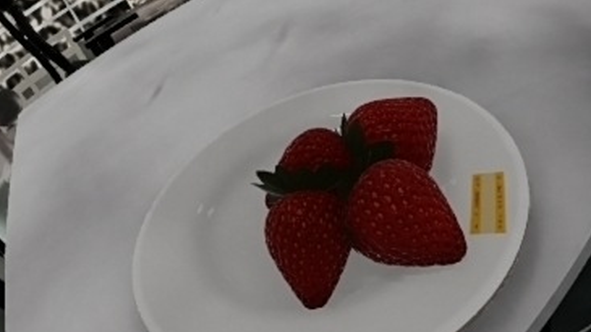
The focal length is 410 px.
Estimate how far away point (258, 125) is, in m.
0.206
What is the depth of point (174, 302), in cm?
14.0
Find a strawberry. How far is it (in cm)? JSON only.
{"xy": [300, 234], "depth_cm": 11.8}
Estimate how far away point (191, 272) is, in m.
0.151
